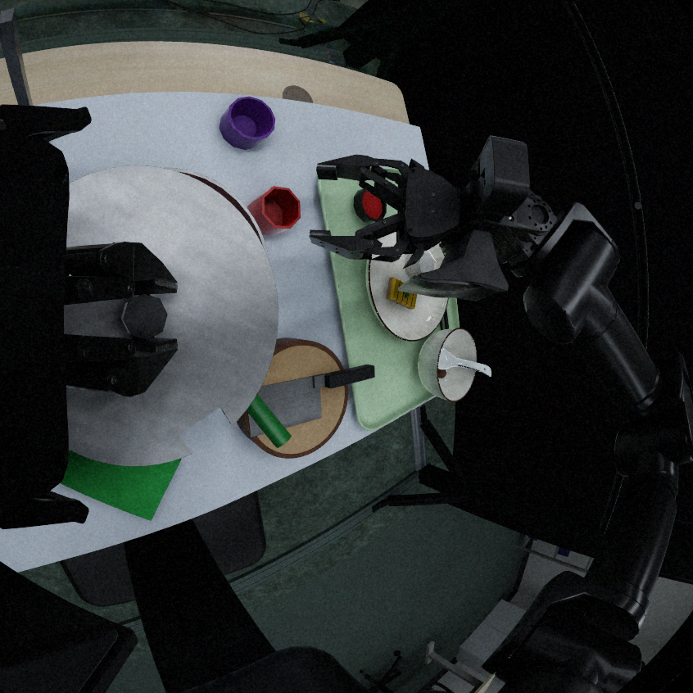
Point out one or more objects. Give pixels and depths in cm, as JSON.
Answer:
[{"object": "red cup", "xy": [283, 206], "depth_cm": 37.5}, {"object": "rail stand", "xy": [20, 79], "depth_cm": 8.6}, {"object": "purple container", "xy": [250, 119], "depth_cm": 33.8}, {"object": "cleaver", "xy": [305, 394], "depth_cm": 38.6}]

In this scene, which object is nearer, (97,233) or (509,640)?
(97,233)

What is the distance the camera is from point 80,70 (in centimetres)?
21.3

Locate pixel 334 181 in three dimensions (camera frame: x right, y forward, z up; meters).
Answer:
(-0.013, 0.424, 0.221)

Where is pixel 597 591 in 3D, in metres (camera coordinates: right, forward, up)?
(0.232, 0.197, -0.221)

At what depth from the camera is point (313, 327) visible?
430mm

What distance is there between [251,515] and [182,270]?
0.841 m

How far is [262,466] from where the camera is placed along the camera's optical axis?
1.318 feet

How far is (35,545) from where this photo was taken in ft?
0.724

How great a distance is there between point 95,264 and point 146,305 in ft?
0.166

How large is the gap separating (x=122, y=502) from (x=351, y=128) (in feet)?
1.874

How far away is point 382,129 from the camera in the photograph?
477 mm

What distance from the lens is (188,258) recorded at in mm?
169

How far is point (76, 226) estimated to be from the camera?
0.127 meters

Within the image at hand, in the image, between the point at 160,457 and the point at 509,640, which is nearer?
the point at 160,457

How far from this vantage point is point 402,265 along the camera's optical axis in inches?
19.88

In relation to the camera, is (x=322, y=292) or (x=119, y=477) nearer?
(x=119, y=477)

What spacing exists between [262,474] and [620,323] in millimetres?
459
